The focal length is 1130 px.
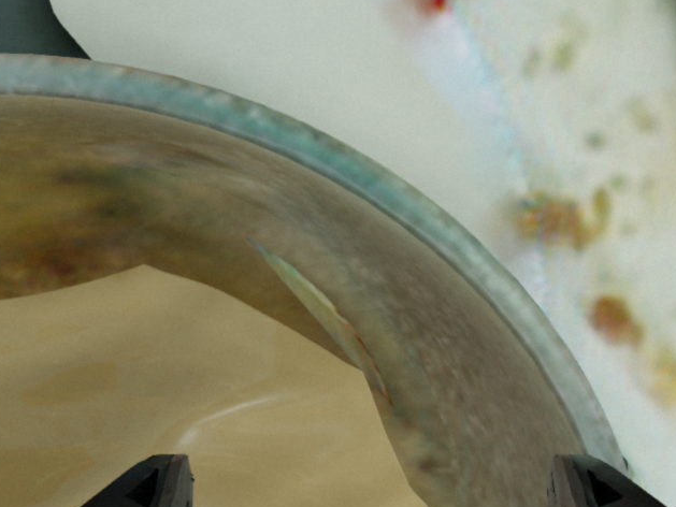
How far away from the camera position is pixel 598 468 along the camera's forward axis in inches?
4.58

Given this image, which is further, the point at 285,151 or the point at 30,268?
the point at 30,268

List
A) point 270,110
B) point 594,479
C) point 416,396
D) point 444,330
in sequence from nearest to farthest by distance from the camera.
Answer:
point 594,479 → point 270,110 → point 444,330 → point 416,396

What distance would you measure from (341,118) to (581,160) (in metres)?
0.05

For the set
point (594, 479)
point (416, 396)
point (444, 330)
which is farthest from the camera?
point (416, 396)

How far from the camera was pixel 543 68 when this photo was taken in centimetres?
21.8

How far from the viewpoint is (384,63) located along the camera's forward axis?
21.7 centimetres

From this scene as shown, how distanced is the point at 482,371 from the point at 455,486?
38 mm

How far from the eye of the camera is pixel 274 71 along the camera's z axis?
216mm

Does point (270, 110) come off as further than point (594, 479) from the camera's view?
Yes

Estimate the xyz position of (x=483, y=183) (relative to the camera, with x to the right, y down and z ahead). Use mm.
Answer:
(29, -14, 224)

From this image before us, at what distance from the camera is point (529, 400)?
19.1 centimetres

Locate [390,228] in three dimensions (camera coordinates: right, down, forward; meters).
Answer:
(0.008, -0.004, 0.182)

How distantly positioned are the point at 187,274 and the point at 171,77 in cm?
8.5

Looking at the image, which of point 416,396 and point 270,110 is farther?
point 416,396

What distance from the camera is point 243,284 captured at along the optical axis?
0.772 ft

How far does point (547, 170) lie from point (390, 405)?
0.06 m

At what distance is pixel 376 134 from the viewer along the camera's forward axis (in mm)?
220

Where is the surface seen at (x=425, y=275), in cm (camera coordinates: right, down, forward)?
(1.5, 0.4, 19.4)

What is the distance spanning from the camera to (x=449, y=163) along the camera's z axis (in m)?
0.22

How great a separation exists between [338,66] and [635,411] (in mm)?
97

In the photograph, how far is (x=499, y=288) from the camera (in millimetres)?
166

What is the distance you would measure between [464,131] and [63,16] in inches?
3.13
